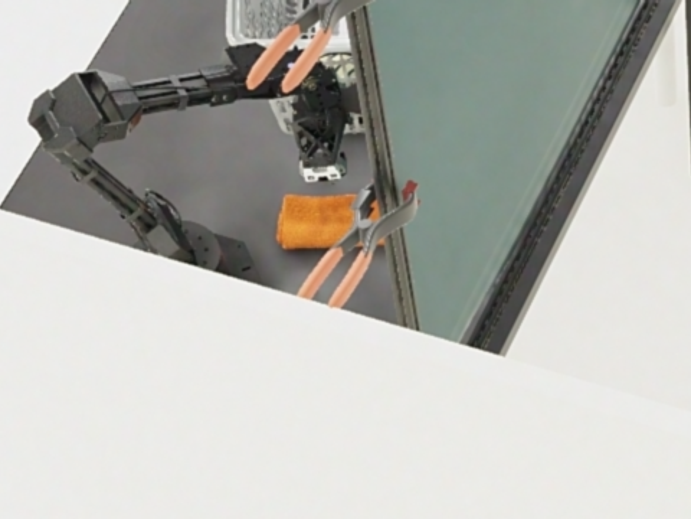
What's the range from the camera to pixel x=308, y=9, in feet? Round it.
10ft
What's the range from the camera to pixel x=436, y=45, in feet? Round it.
11ft
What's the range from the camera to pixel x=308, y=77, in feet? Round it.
13ft
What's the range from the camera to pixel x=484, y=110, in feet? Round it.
12ft
